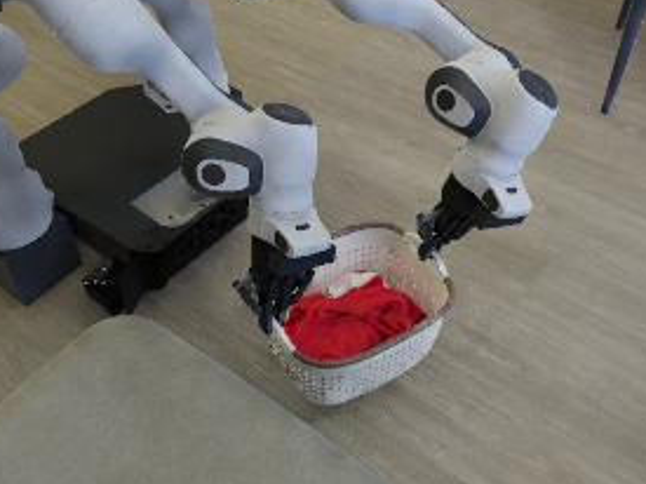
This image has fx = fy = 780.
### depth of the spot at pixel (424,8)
Close to 118 cm.

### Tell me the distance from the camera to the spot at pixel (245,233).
Close to 162 cm.

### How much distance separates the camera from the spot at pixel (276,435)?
Roughly 93 cm.

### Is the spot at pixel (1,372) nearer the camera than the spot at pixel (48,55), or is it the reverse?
That would be the spot at pixel (1,372).

